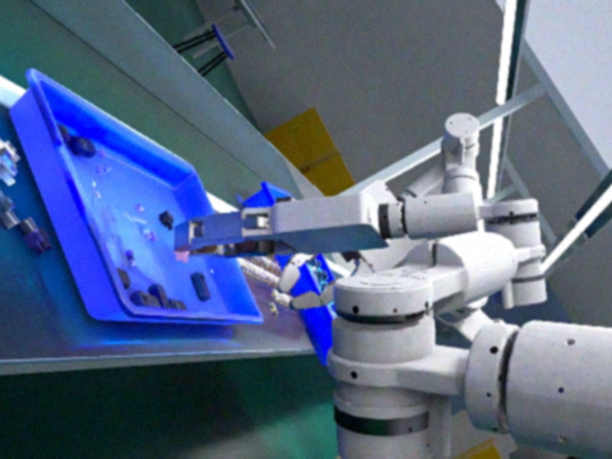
1. Compute the depth of the dark purple assembly seen at x=36, y=237 in camera coordinates. Give it in mm.
Roughly 628 mm from the viewpoint.
2. Which of the spot at x=131, y=320 and the spot at x=142, y=437 is at the greater distance from the camera?
The spot at x=142, y=437.
3. Range to the spot at x=436, y=321 (mm)?
1115 mm from the camera.
4. Guess how far the spot at x=460, y=376 is from the lens. Give it in mm.
It's about 485 mm away.
5. how far behind the spot at x=35, y=205, depth-wise, is the spot at x=255, y=144 (mm)?
Something like 1509 mm.
6. How far are the spot at x=436, y=321 and the dark purple assembly seen at x=36, y=237 from each other (mm)?
I'd say 698 mm.
7. distance camera the spot at x=611, y=203
Give it in mm.
I'd say 2294 mm.
